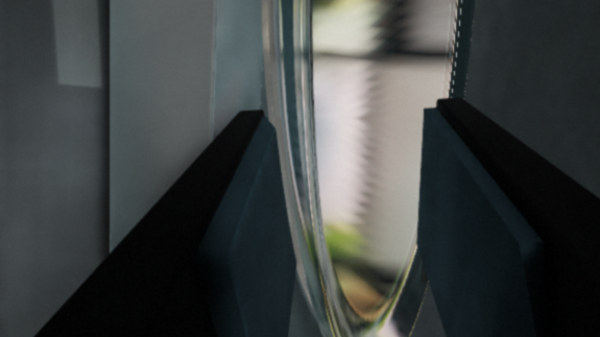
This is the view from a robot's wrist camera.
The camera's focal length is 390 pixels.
Estimate the left/right move needed to align the gripper with pixel <482, 2>.
A: left by 10.4 cm
B: right by 10.4 cm
B: right by 10.4 cm
How much reach is still needed along the approach axis to get level with pixel <482, 2>?
A: 24.5 cm
B: 12.2 cm
A: 24.5 cm
For alignment with pixel <482, 2>, how much vertical motion in the tool frame does the gripper need in cm?
up by 1.8 cm
